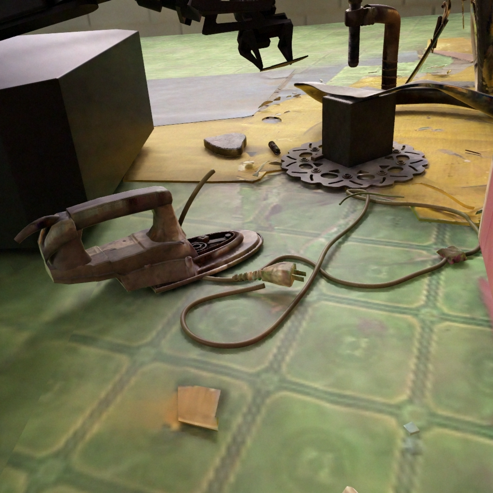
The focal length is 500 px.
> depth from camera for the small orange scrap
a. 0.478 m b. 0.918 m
a.
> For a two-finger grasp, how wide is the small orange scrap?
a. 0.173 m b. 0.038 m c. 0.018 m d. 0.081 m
b.
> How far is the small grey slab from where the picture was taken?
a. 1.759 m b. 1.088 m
b.
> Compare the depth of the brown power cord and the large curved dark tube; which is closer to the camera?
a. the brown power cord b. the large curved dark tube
a.
